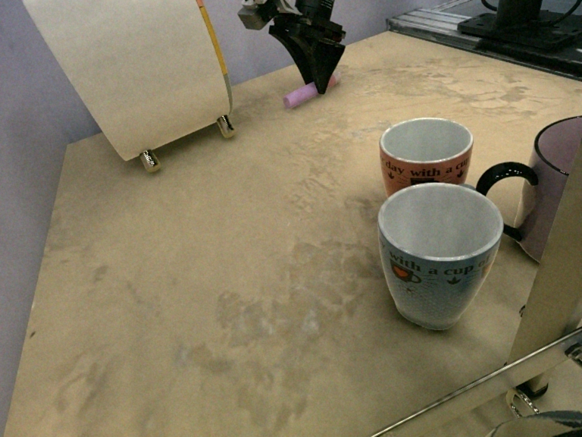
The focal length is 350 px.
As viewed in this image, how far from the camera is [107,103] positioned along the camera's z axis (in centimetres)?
41.2

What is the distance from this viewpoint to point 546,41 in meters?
0.528

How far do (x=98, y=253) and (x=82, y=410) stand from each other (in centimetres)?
18.1

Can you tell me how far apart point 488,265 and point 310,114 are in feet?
1.332

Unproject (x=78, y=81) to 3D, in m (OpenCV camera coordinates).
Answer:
(-0.234, -0.151, 0.389)

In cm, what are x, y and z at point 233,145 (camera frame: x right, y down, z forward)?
(-8.5, -10.9, 52.5)

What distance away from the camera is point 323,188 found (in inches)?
15.85

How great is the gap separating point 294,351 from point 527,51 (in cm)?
58.9

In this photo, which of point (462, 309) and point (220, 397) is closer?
point (462, 309)

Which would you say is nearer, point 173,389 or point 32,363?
point 173,389

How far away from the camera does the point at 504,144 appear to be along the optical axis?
395 mm

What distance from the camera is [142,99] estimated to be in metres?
0.429

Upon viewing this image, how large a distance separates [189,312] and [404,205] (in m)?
0.202

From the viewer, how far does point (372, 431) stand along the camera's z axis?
0.701 feet

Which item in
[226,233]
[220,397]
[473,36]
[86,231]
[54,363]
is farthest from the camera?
[473,36]

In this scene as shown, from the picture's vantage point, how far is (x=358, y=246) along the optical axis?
1.072 ft

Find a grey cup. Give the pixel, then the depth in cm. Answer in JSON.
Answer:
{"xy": [445, 230], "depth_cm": 25.2}

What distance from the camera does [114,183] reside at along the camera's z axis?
513mm

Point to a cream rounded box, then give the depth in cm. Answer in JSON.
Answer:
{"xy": [117, 55], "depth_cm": 39.4}
